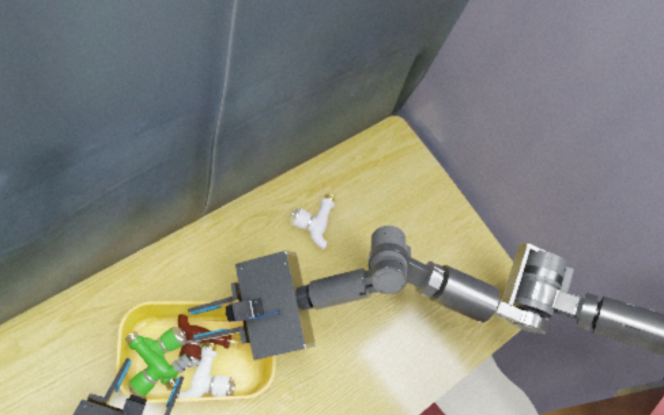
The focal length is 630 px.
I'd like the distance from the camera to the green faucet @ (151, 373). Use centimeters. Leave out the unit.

100.1

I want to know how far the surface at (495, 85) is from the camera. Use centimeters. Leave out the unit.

111.1

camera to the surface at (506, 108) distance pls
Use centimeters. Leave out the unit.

111.8

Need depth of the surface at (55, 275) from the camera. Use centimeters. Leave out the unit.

97.3

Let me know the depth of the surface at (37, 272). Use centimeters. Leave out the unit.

89.6

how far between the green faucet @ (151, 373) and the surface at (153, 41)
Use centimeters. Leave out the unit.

56.0

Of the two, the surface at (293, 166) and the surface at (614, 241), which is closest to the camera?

surface at (614, 241)

